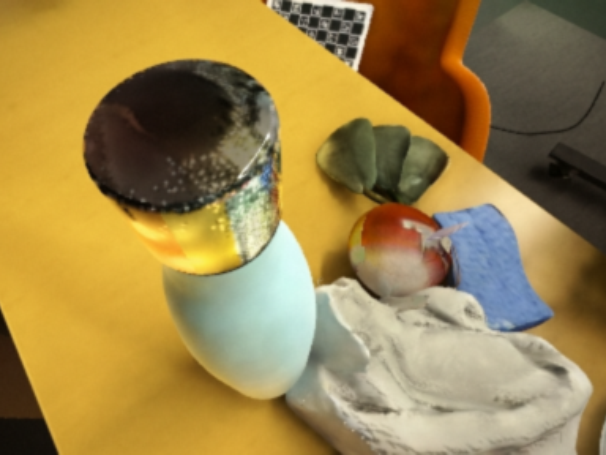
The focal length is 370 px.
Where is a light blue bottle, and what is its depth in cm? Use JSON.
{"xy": [240, 335], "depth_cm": 11.8}
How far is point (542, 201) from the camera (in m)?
1.195
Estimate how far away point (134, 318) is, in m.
0.320
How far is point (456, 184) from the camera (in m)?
0.368
